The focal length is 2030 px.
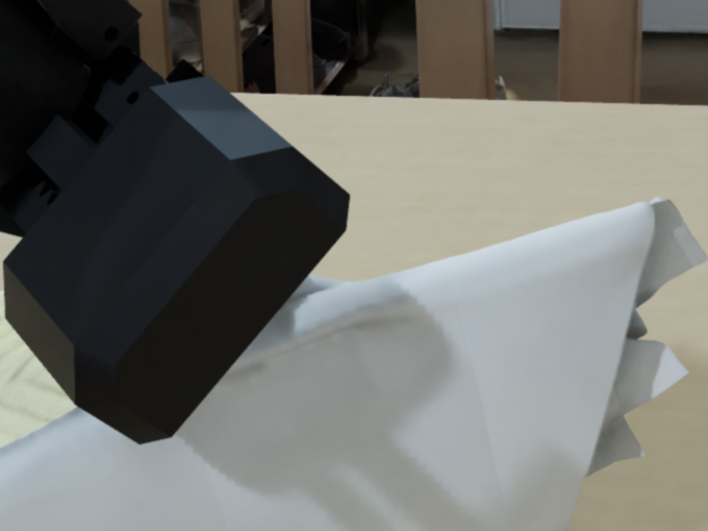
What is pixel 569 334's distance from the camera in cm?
50.4

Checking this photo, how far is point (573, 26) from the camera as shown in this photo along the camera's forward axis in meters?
1.13

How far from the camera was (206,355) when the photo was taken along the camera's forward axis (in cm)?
37.4

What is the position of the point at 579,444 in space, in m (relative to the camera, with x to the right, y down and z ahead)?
(0.057, 0.045, 0.515)

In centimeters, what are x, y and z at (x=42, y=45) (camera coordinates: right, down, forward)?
(-6.2, -4.4, 40.5)

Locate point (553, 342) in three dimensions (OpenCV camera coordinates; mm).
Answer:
(49, 19, 503)

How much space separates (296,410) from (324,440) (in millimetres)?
11

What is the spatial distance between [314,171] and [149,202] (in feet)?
0.10

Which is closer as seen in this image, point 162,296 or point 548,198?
point 162,296

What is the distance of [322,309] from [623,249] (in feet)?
0.25

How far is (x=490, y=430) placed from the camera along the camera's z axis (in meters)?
0.51

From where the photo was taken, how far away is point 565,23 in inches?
44.55

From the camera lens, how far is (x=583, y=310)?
0.50 metres

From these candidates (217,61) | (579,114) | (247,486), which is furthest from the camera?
(217,61)

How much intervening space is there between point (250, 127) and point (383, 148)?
559mm

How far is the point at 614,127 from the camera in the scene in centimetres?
93.3

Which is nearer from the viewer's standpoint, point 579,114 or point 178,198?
point 178,198

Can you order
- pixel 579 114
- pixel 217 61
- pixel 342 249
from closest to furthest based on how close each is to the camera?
pixel 342 249
pixel 579 114
pixel 217 61

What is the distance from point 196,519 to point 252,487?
0.053 feet

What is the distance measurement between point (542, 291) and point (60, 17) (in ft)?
0.50

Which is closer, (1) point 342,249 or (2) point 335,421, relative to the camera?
(2) point 335,421

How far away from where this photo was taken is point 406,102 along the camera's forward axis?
0.98m

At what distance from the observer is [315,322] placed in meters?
0.48
